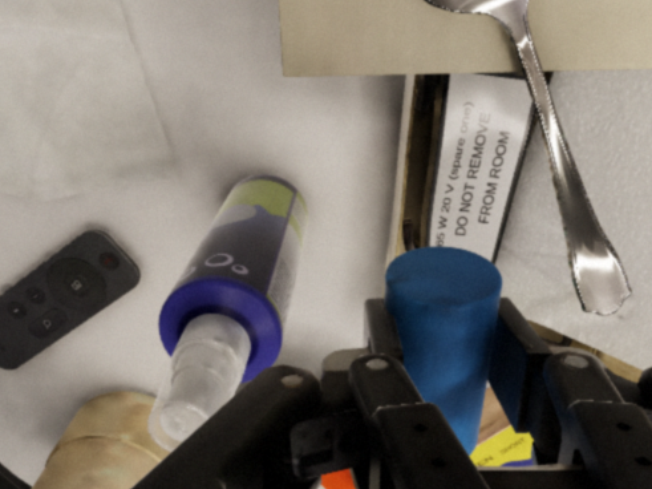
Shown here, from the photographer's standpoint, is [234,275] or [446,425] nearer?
[446,425]

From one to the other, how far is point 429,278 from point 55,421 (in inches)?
15.60

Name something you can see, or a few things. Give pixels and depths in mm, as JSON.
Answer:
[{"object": "white cloth", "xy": [0, 81], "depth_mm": 339}, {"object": "dark grey remote", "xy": [53, 283], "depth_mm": 381}]

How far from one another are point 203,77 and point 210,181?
0.059 metres

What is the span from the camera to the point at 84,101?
1.118ft

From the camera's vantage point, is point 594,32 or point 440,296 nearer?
point 440,296

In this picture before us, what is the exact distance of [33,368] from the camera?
42.2 cm

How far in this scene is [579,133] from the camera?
0.932 ft

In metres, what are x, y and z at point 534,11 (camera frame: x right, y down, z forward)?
(0.064, -0.071, 0.189)

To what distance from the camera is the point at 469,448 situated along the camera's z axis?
0.558ft

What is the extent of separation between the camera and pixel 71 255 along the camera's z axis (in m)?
0.373

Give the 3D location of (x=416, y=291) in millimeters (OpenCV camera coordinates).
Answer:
(22, 12, 146)

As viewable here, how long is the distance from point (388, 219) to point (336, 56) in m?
0.172

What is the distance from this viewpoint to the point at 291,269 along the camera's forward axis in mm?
277

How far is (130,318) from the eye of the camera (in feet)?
1.311

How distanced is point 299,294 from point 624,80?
0.217 m

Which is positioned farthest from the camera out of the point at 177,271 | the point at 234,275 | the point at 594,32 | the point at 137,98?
the point at 177,271

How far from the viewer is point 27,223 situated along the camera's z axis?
37.5 cm
